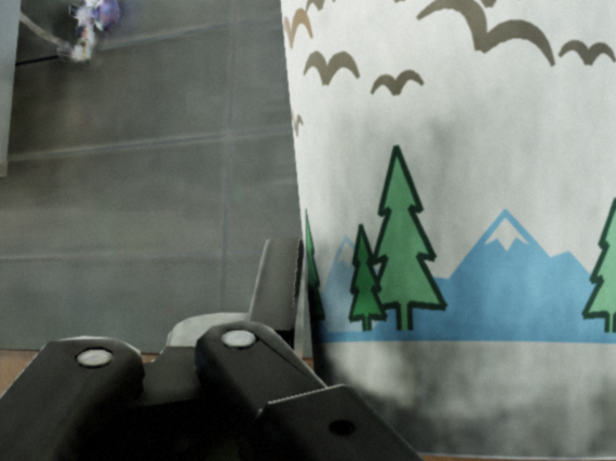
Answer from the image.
Is point (398, 157) less than 9.2cm out from the lens?
A) No
B) Yes
A) No
Between point (594, 206) and point (340, 451), which is further from where the shot was taken?
A) point (340, 451)
B) point (594, 206)
B) point (594, 206)
How far is point (517, 310) from me, looking through this camera?
A) 20cm
B) 12cm
C) 7cm
D) 4cm
B) 12cm
